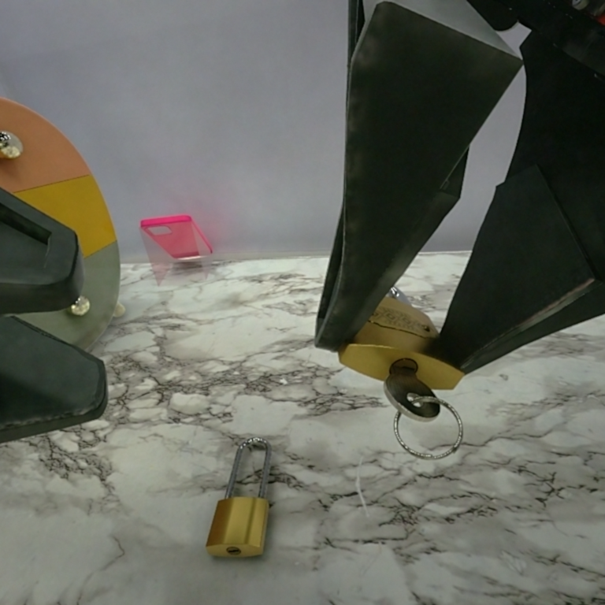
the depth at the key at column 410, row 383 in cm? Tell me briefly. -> Close to 9.3cm.
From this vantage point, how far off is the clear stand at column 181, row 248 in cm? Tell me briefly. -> 50.9cm, roughly.
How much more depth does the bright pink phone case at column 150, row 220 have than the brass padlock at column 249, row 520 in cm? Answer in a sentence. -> The bright pink phone case at column 150, row 220 is 29.8cm farther back.
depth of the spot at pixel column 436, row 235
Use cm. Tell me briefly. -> 56.4cm from the camera.
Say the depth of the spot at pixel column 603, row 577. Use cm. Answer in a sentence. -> It's 16.3cm away.
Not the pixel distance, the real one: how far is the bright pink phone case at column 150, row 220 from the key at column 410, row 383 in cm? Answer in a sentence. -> It comes to 48.6cm.
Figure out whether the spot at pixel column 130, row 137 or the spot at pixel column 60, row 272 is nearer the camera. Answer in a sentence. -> The spot at pixel column 60, row 272 is closer to the camera.
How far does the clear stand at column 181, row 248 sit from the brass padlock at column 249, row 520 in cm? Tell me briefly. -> Straight line: 40.4cm.
